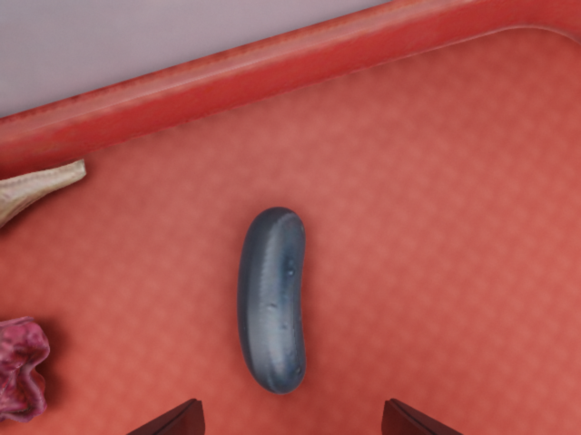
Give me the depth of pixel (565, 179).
About 187 mm
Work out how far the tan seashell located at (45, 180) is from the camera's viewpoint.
About 177 mm
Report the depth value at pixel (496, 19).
About 184 mm
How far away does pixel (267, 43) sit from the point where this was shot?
About 174 mm
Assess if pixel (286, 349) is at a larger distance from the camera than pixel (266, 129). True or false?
False
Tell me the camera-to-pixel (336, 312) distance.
About 186 mm
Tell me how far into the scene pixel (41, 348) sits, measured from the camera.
About 169 mm
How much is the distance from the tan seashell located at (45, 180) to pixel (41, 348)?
About 63 mm
